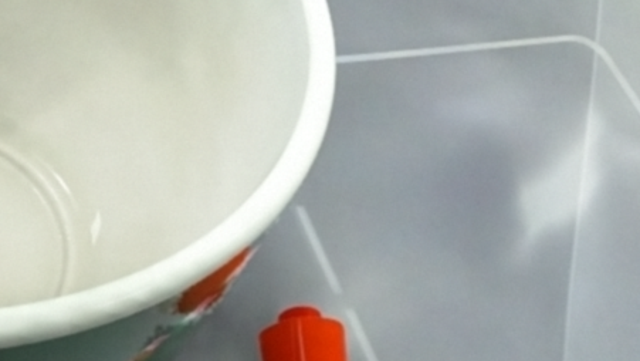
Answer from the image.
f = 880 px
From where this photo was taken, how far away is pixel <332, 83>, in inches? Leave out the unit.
5.2
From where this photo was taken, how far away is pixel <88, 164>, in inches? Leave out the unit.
7.8
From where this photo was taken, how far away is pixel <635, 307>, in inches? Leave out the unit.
10.0
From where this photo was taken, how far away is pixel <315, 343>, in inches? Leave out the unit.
6.8
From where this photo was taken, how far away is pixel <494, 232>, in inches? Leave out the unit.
10.1
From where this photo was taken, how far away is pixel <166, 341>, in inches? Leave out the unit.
4.7
